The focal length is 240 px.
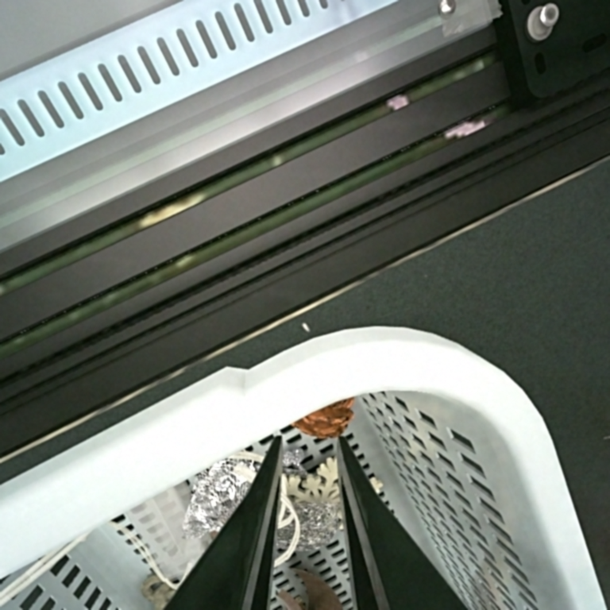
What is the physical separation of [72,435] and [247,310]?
0.437 feet

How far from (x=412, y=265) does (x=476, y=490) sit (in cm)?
11.8

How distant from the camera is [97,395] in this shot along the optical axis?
16.2 cm

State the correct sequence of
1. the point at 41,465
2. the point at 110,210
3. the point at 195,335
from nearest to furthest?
the point at 41,465, the point at 110,210, the point at 195,335

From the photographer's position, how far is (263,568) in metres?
0.085

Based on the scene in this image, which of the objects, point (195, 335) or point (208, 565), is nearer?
point (208, 565)

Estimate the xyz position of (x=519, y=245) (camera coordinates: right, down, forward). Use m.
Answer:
(0.148, -0.041, 0.167)

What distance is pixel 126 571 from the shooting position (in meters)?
0.167

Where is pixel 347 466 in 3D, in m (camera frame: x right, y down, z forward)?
(0.016, 0.061, 0.091)

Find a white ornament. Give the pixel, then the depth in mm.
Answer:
(294, 545), 122 mm

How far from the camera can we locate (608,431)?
0.204 m

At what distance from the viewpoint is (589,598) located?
0.237 ft

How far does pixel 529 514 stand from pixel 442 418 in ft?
0.097

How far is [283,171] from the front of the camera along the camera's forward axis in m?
0.140

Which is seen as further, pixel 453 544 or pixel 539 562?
pixel 453 544

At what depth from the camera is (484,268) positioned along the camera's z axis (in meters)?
0.166

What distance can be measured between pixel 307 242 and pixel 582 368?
0.774ft

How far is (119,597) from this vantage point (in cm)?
16.0
